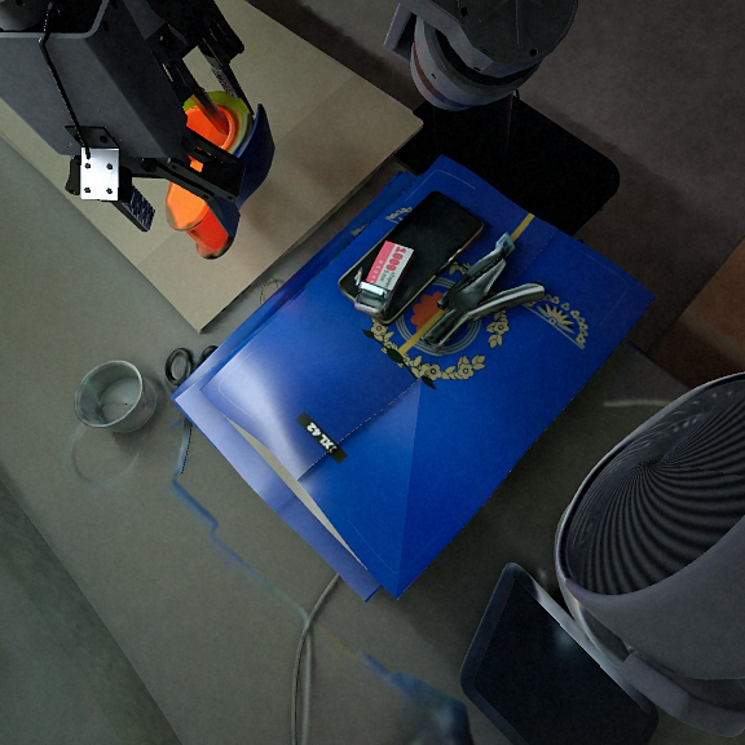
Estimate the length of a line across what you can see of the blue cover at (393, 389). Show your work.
True size ≈ 38.8 cm
Edges: (297, 495), (548, 222)
Size in pixels = sqrt((548 - 297)^2 + (495 - 222)^2) = 371 px
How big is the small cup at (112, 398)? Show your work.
True size ≈ 8.1 cm
Edges: (87, 373), (140, 426)
Size in pixels = sqrt((140 - 87)^2 + (426 - 373)^2) = 75 px
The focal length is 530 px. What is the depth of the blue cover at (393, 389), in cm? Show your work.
Distance = focal length * true size / size in pixels = 530 * 38.8 / 371 = 55.4 cm
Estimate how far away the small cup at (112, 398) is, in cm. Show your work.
Distance = focal length * true size / size in pixels = 530 * 8.1 / 75 = 57.2 cm
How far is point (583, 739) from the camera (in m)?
0.442
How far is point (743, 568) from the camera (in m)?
0.254
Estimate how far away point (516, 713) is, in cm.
45.3
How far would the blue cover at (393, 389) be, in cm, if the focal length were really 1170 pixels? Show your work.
Distance = focal length * true size / size in pixels = 1170 * 38.8 / 371 = 122.4 cm
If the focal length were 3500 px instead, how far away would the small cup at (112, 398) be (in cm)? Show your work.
Distance = focal length * true size / size in pixels = 3500 * 8.1 / 75 = 378.0 cm
